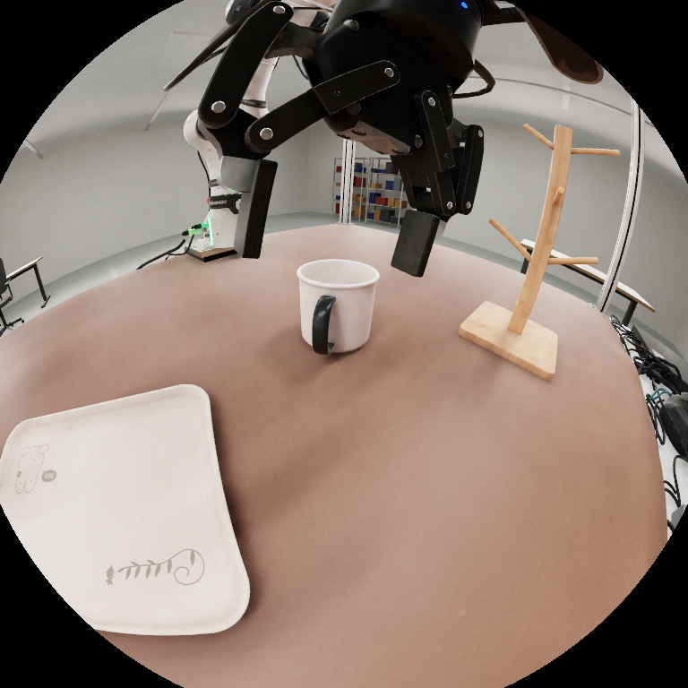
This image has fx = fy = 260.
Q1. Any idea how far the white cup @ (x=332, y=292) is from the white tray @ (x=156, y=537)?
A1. around 10.5 inches

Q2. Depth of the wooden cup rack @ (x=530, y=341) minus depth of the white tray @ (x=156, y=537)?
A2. around 8.8 inches

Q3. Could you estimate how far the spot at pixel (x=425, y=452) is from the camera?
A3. around 7.9 inches

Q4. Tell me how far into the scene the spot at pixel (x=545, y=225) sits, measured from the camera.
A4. around 10.2 inches

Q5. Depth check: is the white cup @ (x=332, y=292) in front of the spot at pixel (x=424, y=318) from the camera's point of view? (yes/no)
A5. yes

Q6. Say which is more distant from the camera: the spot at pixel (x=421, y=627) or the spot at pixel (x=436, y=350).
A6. the spot at pixel (x=436, y=350)

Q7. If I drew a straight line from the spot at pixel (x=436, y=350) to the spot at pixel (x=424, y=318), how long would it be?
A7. around 3.4 inches

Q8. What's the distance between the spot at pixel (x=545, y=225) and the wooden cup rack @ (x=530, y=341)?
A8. around 7.1 inches

